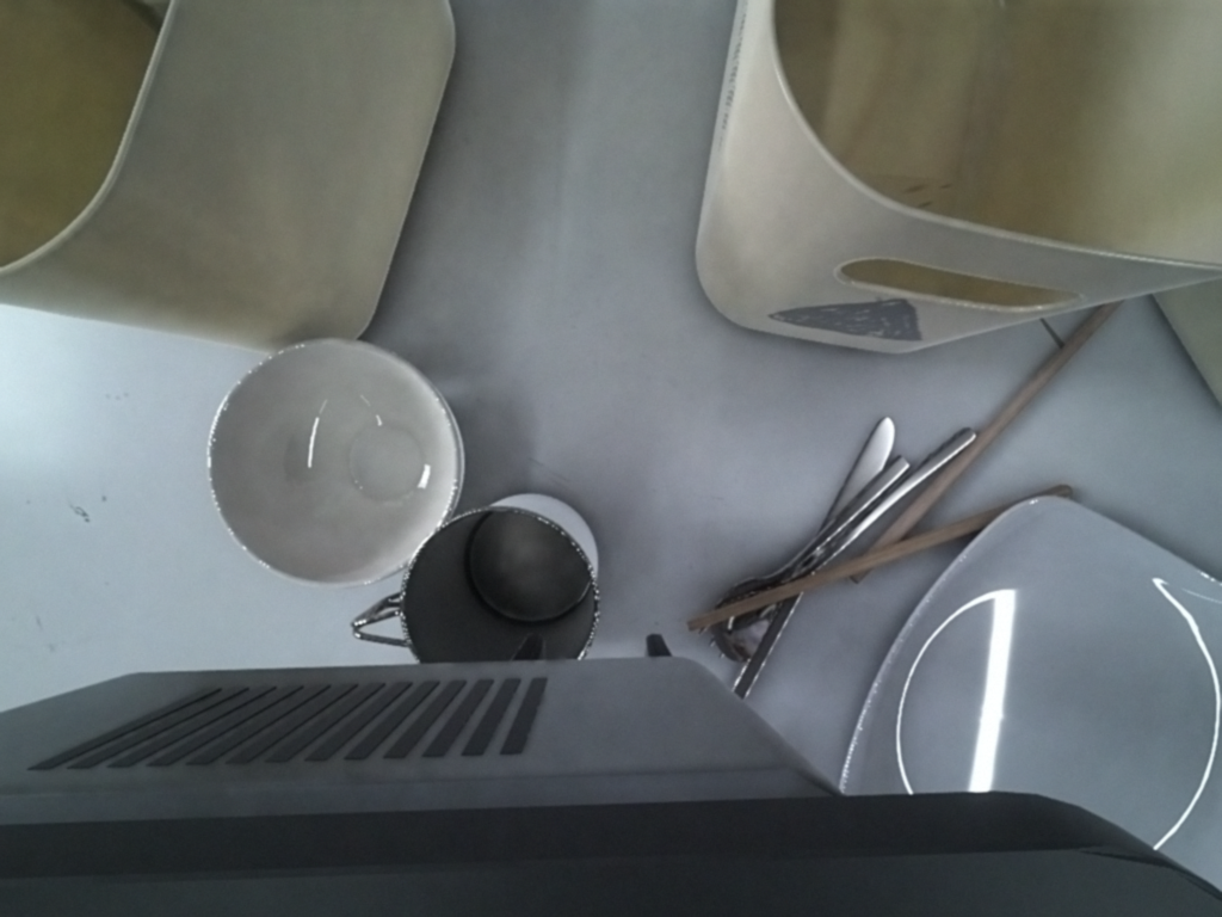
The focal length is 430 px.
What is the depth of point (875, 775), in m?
0.252
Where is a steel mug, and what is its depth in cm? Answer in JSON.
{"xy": [454, 597], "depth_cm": 23.0}
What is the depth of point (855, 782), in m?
0.244
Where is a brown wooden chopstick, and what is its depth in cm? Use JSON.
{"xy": [1108, 309], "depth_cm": 25.1}
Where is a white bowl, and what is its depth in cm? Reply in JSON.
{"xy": [378, 479], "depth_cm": 24.8}
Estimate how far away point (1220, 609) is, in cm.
24.9
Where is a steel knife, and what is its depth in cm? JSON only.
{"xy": [866, 466], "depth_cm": 25.5}
